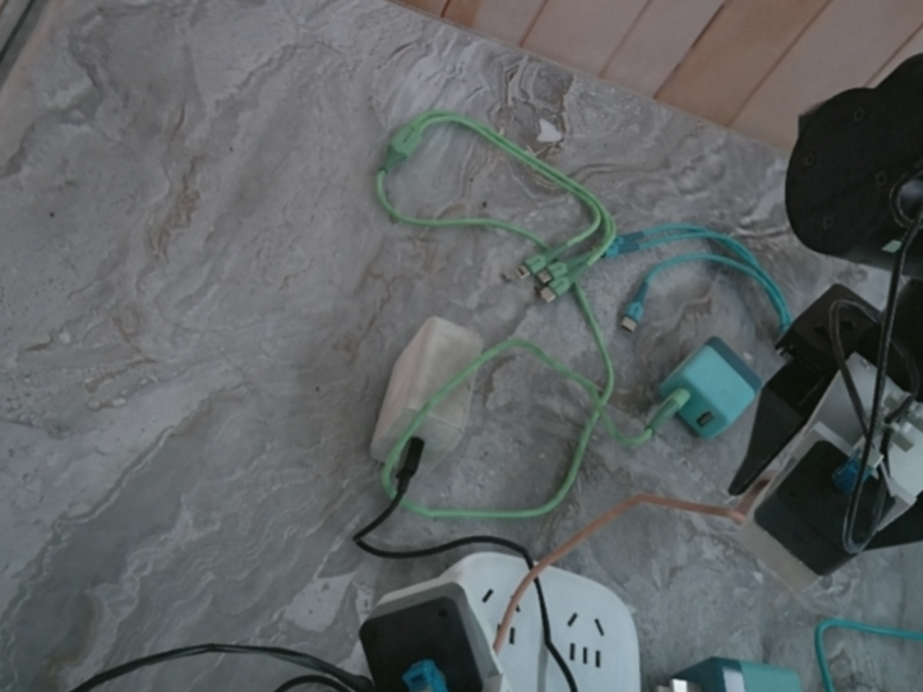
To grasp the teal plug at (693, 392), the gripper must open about 0.050 metres.
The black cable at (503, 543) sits 0.476 metres from the camera.
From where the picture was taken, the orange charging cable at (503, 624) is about 0.438 metres away.
